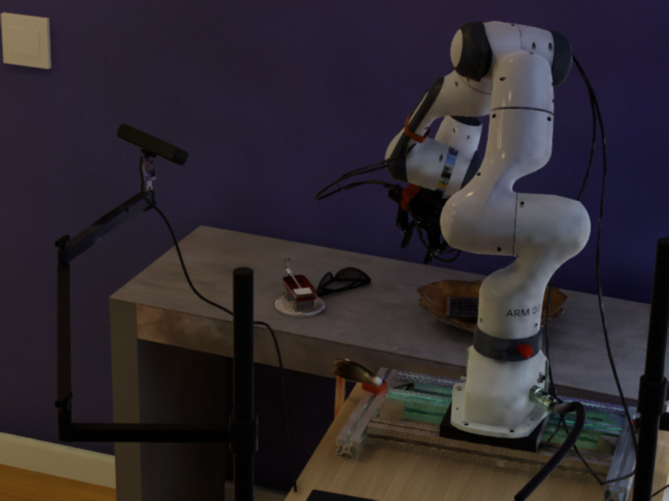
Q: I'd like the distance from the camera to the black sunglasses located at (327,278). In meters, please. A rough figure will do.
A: 3.9 meters
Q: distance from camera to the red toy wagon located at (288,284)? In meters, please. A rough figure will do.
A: 3.8 meters
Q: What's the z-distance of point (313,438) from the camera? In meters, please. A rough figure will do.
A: 4.3 meters
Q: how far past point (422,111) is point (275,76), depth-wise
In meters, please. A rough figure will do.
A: 0.6 meters
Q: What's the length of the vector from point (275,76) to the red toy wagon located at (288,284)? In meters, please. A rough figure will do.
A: 0.5 meters
